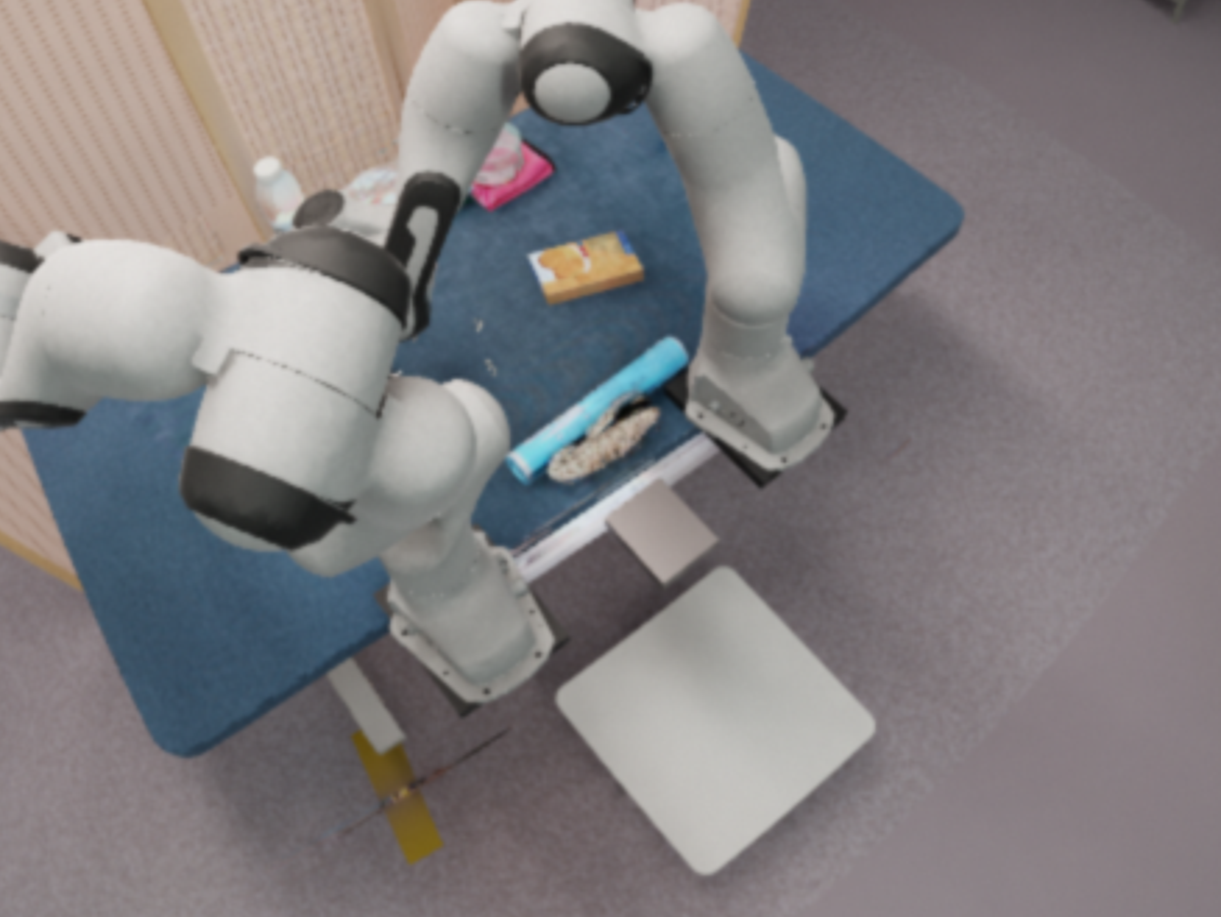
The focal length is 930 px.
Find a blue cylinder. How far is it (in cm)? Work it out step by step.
Location: (539, 455)
Edge pixels: (513, 473), (682, 346)
Size in pixels = sqrt((682 - 513)^2 + (473 - 346)^2) = 211 px
True size ≈ 30.1 cm
Depth = focal length * true size / size in pixels = 930 * 30.1 / 211 = 132.7 cm
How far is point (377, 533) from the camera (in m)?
0.790
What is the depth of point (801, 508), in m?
1.989
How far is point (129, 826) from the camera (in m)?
1.675
